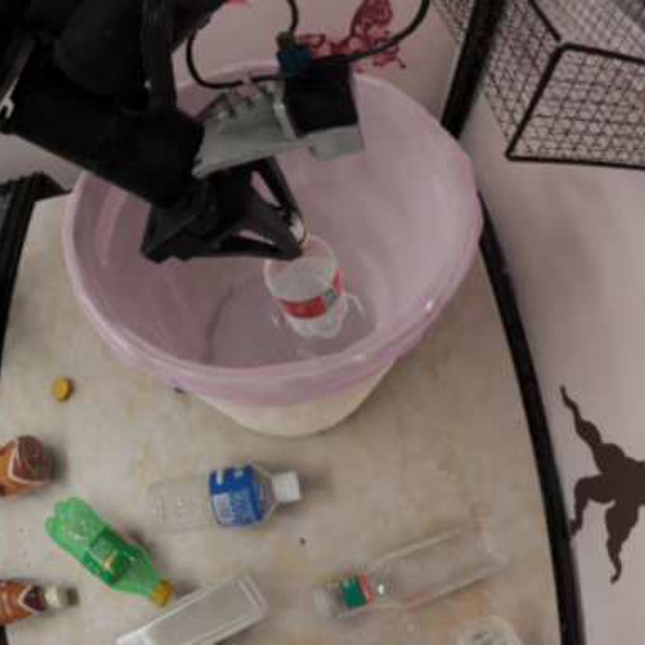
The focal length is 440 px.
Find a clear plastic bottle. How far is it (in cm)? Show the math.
Position in the image: (288, 283)
Edges: (272, 297), (336, 260)
Span in the image = √((336 - 272)² + (297 - 260)²) = 74 px
True span ≈ 5.9 cm
Depth = focal length · true span / span in the image = 440 · 5.9 / 74 = 35.1 cm
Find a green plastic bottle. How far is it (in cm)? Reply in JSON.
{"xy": [98, 551], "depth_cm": 35.9}
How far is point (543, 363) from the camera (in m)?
0.539
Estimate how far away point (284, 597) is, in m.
0.408
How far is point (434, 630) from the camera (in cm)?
39.7
